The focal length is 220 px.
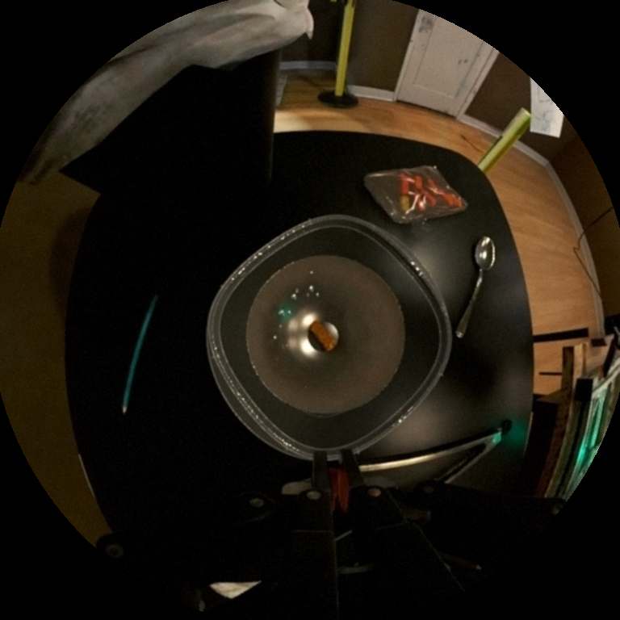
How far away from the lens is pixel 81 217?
0.244m

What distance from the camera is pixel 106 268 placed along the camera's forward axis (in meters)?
0.238

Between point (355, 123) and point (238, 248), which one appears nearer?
point (238, 248)

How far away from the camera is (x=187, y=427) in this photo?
0.204 meters

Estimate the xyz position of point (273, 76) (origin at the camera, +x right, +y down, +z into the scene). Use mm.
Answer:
(-28, -179, 99)

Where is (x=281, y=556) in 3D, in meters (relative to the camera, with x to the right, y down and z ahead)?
(-0.041, 0.349, 0.169)

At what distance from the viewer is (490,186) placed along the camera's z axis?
0.875 ft

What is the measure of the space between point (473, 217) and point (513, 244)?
0.095m

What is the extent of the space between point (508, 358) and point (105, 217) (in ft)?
2.288

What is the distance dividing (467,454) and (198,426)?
0.341 m

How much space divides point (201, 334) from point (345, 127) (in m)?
1.636

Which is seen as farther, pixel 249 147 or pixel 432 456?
pixel 432 456

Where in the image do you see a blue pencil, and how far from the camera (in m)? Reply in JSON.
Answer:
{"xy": [131, 369], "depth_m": 0.208}

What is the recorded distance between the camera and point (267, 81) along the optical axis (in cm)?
9.8

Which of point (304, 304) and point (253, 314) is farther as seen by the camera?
point (304, 304)

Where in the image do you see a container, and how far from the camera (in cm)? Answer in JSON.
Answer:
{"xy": [372, 307], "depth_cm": 19.7}

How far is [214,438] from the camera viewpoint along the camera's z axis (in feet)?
0.666

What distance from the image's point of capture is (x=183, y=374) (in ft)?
0.705

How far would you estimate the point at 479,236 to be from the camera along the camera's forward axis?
246 millimetres
